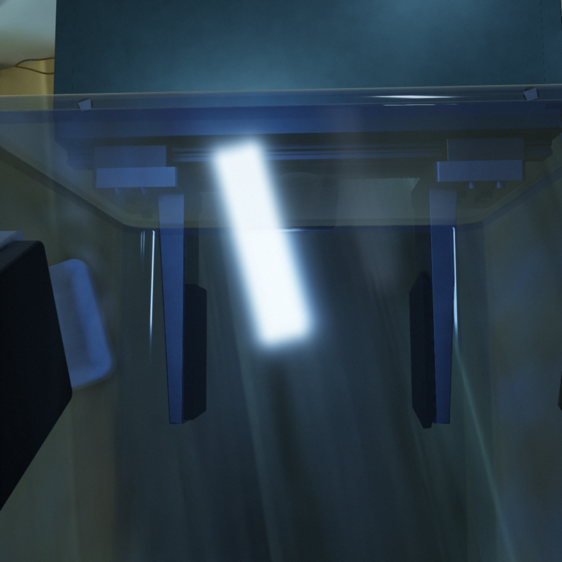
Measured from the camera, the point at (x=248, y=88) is 174 mm away.
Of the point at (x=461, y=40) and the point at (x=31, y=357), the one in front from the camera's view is the point at (x=31, y=357).
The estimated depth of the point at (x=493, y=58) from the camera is 171 mm.
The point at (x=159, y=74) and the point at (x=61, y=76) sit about 30 mm from each other.
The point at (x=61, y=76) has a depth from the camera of 177 mm.
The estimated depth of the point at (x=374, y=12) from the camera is 174 mm.
